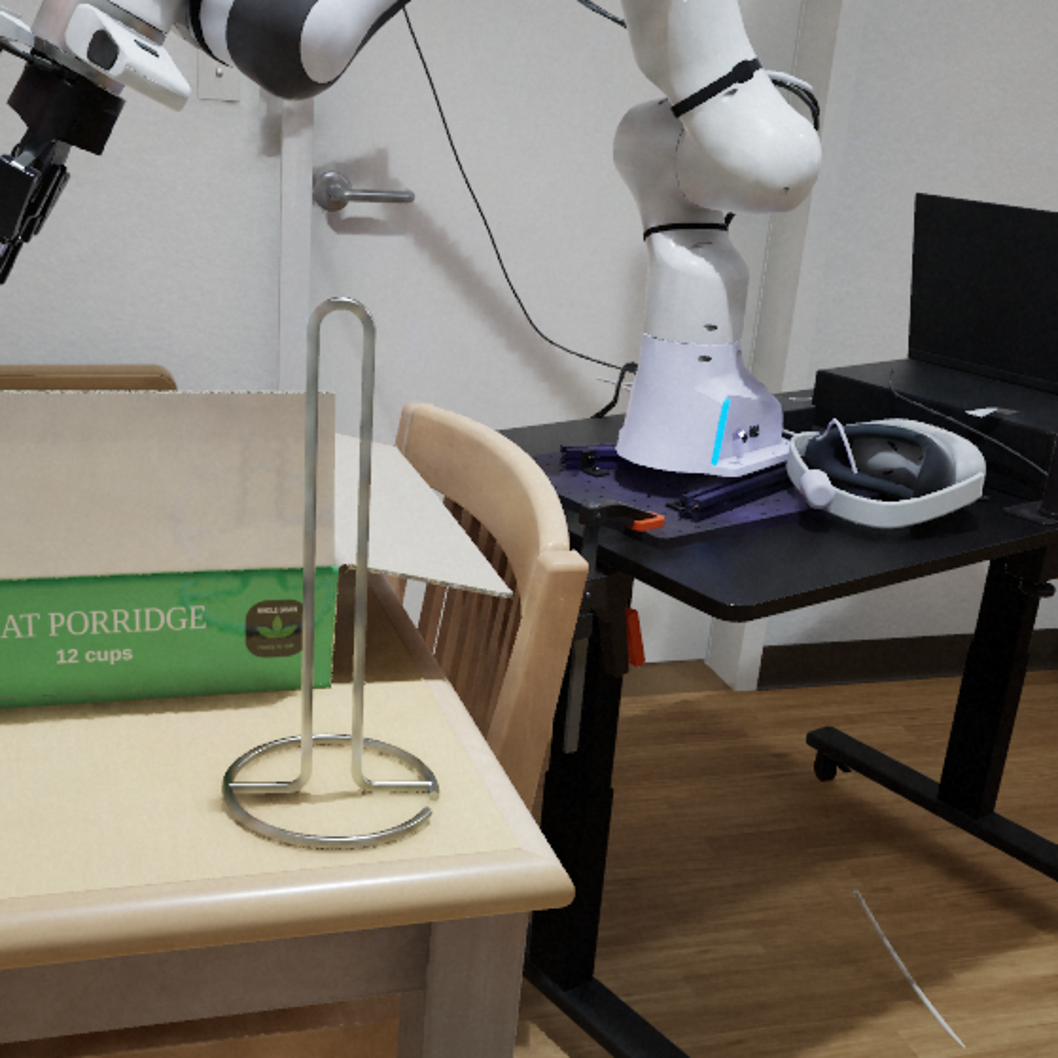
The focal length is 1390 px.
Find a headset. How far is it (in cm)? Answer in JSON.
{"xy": [903, 449], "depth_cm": 160.1}
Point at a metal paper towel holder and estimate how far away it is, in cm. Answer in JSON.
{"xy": [309, 667], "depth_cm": 83.5}
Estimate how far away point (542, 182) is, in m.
2.50
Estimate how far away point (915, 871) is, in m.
2.28
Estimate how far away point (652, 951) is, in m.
2.03
